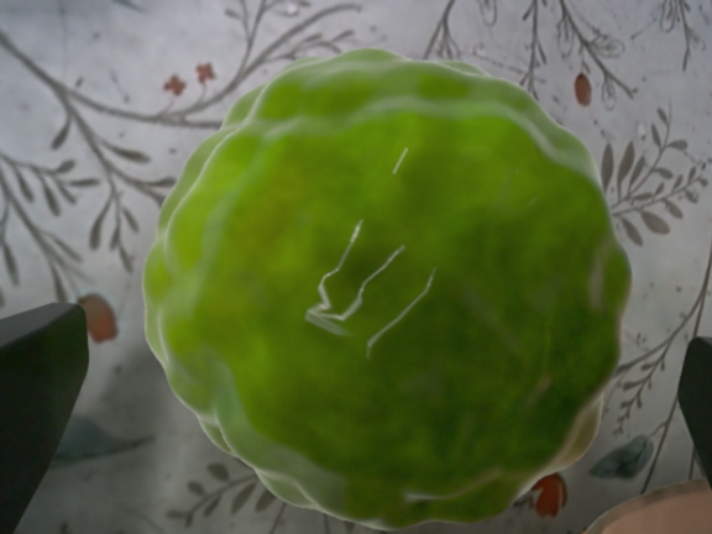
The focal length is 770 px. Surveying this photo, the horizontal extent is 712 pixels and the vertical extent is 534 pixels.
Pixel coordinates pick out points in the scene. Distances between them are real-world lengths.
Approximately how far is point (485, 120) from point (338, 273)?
0.091ft

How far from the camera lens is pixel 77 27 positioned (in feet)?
0.46

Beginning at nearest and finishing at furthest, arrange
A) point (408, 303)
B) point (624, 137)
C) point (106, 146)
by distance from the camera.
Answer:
point (408, 303) < point (106, 146) < point (624, 137)

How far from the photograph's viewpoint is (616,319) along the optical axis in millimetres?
104

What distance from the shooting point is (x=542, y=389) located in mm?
96

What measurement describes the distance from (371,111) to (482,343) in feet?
0.11

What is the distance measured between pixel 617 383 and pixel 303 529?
0.10 m

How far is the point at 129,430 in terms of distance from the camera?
148 millimetres

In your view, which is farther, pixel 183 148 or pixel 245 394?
pixel 183 148

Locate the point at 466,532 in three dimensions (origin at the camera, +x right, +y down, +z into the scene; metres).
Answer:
(0.027, 0.064, 0.186)

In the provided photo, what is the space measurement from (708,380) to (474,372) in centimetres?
3.6

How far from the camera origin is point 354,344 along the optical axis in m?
0.09

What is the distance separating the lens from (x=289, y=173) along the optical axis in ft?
0.32

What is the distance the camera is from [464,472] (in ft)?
0.31

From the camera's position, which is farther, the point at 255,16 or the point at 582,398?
the point at 255,16

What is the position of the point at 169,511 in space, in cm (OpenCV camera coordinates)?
(-3.7, 4.8, 15.2)

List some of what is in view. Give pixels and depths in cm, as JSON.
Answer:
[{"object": "green round fruit", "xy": [354, 292], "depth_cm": 9.1}]

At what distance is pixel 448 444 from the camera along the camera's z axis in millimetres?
93
